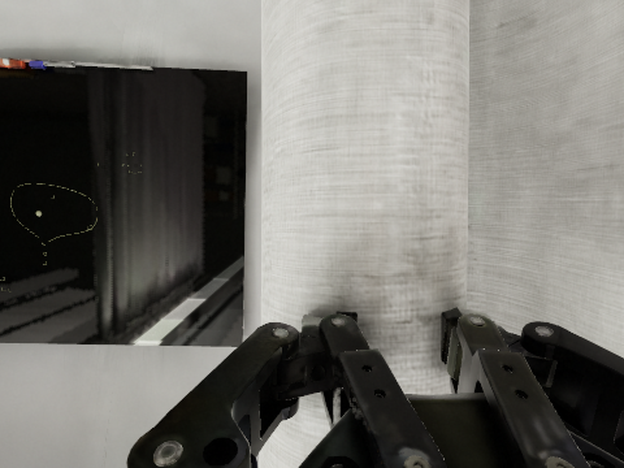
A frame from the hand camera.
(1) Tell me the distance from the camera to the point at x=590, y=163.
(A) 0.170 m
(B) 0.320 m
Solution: (A) 0.170 m
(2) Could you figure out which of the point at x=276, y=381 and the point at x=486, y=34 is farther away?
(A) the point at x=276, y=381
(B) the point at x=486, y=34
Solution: (B) the point at x=486, y=34
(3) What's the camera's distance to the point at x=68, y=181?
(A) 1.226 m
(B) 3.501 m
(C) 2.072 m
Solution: (A) 1.226 m
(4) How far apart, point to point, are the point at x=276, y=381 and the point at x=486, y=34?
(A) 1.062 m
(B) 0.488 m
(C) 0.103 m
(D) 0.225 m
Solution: (D) 0.225 m
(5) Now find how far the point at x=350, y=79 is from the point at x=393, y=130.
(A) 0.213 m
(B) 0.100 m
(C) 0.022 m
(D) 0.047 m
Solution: (C) 0.022 m
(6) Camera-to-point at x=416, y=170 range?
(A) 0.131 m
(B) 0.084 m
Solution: (A) 0.131 m
